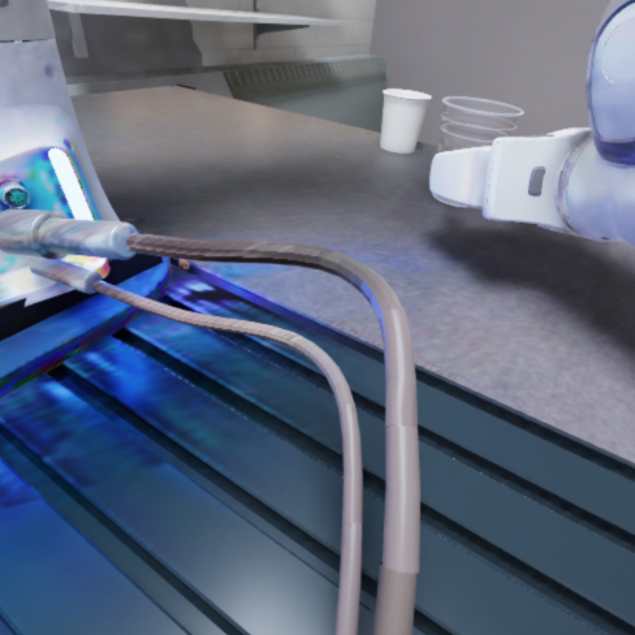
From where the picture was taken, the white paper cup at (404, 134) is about 27 inches away.
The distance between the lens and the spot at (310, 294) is 14 inches.
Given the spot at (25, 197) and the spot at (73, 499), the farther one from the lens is the spot at (25, 197).
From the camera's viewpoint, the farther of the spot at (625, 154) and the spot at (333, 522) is the spot at (625, 154).
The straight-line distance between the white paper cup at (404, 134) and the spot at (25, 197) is 24 inches.
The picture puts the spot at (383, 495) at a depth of 9 inches.
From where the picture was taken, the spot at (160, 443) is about 10 inches away.
